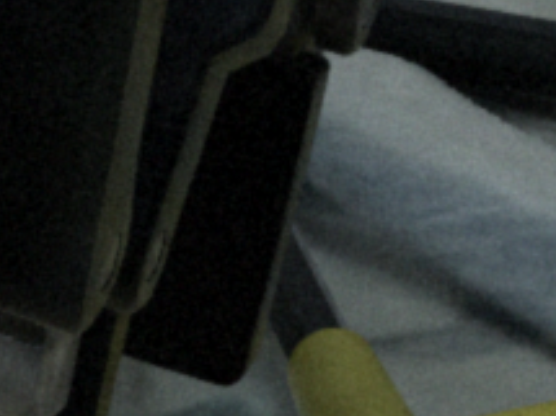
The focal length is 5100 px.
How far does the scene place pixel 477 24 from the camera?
29.19 inches

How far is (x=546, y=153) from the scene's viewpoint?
72.2cm

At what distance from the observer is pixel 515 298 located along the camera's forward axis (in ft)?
2.141

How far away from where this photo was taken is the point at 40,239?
43.9 centimetres

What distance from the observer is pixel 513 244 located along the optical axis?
669 mm

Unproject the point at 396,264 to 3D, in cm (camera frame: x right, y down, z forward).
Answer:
(1.6, 0.7, 66.6)

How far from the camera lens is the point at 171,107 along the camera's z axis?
462 millimetres

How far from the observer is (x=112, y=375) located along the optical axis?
1.566 feet

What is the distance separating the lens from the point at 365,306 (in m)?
0.657

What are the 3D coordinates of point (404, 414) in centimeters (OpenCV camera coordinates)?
(1.5, 2.4, 59.8)

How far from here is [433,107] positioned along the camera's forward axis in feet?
2.374
